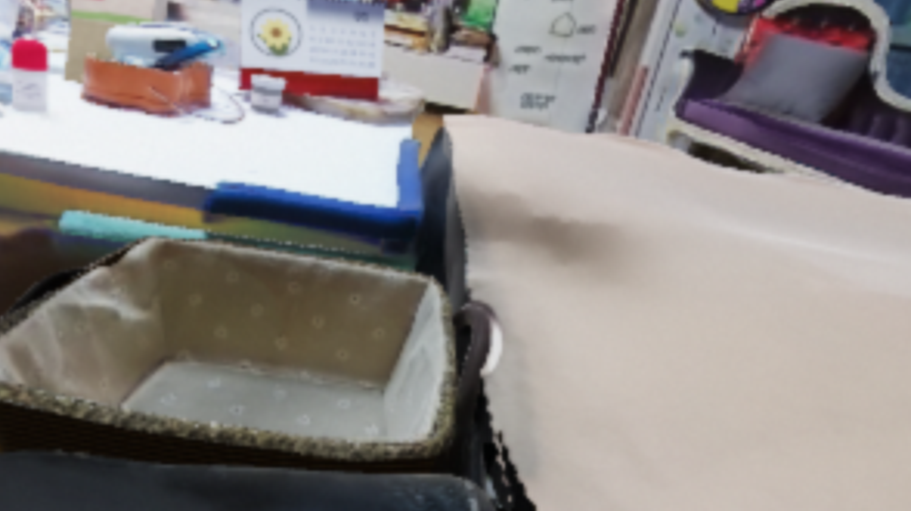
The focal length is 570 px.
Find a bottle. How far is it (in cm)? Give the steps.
Pixel: (32, 57)
Edges: (29, 37), (29, 113)
Size in pixels = 113 - 37 = 76 px
Physical size ≈ 8.7 cm
Depth = focal length * physical size / size in pixels = 570 * 8.7 / 76 = 65.2 cm
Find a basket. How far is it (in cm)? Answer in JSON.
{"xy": [57, 373], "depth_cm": 31.5}
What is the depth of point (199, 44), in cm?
79.6
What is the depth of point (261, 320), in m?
0.42
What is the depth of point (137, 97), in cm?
75.9
